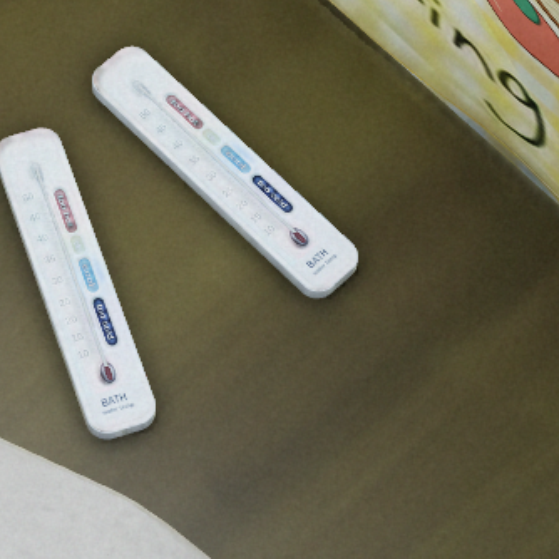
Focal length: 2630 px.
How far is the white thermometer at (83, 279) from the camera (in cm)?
112.7
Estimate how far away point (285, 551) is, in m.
1.06
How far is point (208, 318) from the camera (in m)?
1.11
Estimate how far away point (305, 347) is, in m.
1.11
